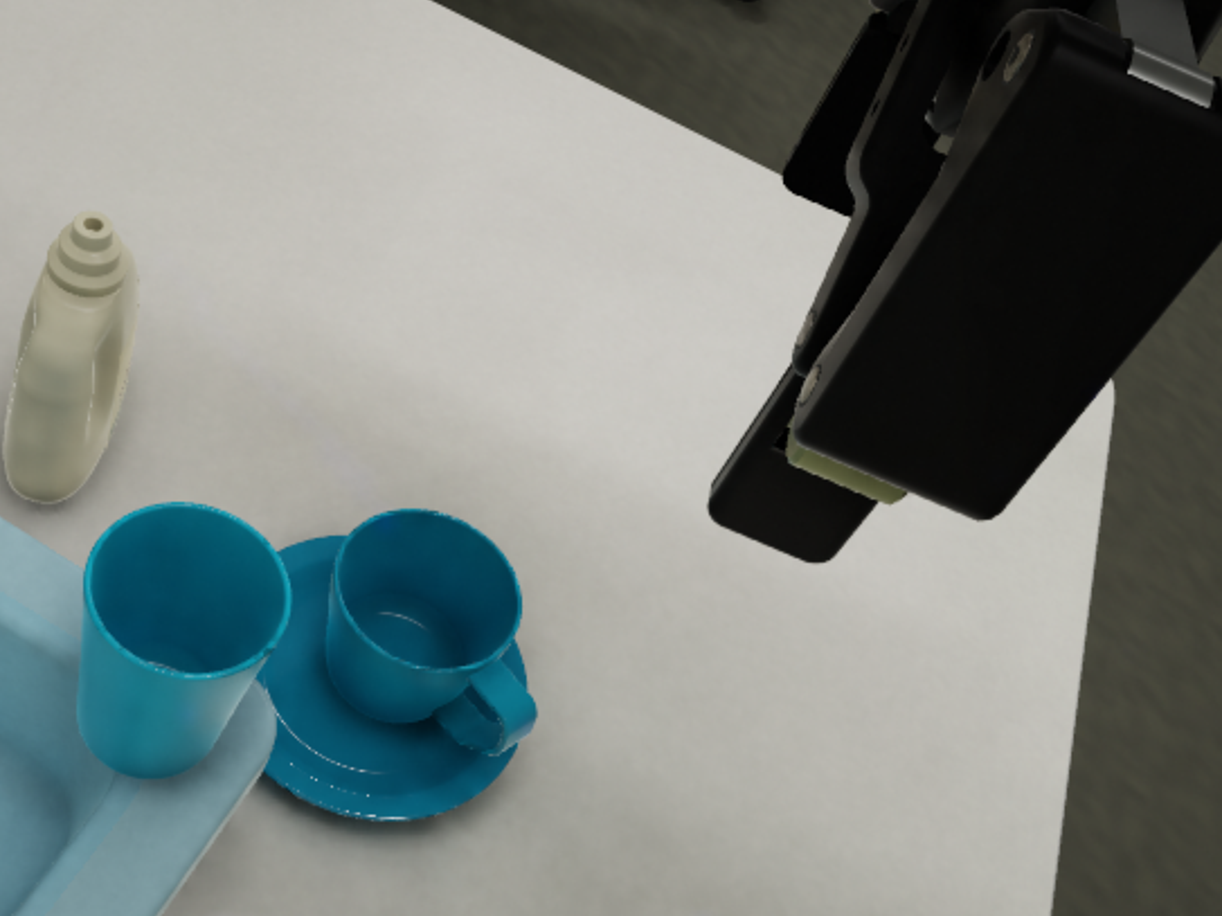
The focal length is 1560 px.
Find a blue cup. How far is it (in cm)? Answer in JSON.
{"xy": [442, 604], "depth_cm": 48.1}
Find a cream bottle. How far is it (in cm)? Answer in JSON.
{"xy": [95, 300], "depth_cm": 43.7}
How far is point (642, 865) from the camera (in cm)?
46.8
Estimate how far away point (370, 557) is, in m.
0.464
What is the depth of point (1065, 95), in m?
0.156
